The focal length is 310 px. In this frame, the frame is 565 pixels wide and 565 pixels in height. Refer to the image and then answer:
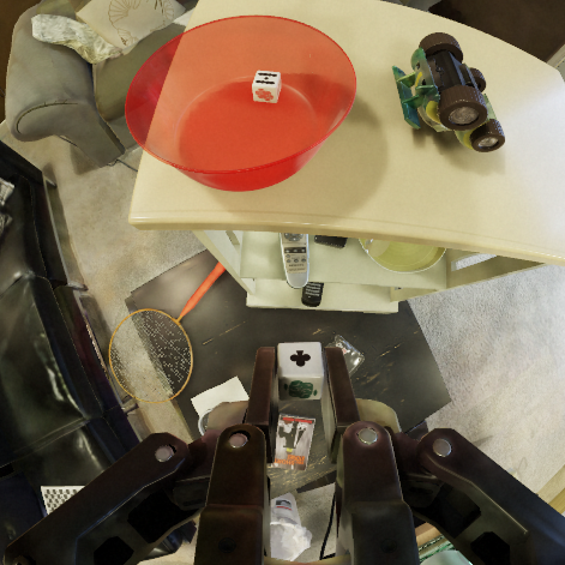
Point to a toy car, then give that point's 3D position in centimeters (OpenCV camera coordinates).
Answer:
[468, 108], at (10.1, -9.8, 13.2)

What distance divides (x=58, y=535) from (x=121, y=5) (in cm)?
169.7

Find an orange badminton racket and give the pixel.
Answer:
[215,275]

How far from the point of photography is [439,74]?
138 millimetres

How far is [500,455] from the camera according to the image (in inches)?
47.37

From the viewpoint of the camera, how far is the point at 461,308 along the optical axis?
130.6 cm

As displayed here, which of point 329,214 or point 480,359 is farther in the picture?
point 480,359

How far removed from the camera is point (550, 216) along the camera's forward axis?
0.583 feet

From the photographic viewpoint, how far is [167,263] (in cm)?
134.7

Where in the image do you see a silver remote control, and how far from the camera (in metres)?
(289, 246), 0.498 metres

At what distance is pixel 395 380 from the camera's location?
878 millimetres

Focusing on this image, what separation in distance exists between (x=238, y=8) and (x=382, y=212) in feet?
0.756

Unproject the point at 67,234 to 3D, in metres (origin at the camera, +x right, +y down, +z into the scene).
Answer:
(-1.131, -0.266, 1.362)

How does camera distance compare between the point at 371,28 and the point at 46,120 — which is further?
the point at 46,120

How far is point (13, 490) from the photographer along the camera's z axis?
2.338ft

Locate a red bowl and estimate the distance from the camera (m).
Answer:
(196, 90), 0.179 m

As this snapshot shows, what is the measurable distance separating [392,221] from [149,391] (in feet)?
4.611

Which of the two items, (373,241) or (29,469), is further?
(29,469)

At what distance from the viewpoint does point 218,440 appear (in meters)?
0.067

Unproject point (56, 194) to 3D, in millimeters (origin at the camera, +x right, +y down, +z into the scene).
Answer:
(-1261, -505, 1383)

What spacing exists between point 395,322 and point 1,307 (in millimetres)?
1467
